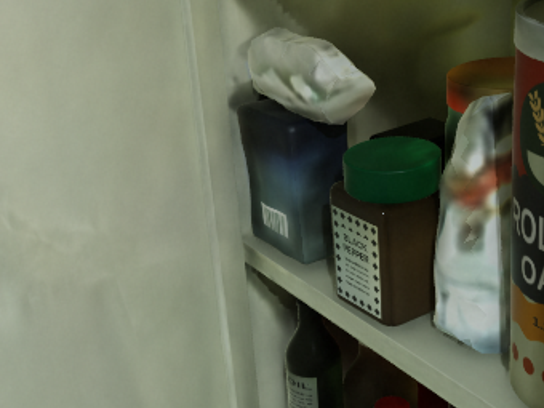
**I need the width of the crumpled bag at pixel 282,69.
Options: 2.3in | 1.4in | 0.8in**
2.3in

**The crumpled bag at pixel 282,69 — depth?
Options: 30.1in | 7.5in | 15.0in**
30.1in

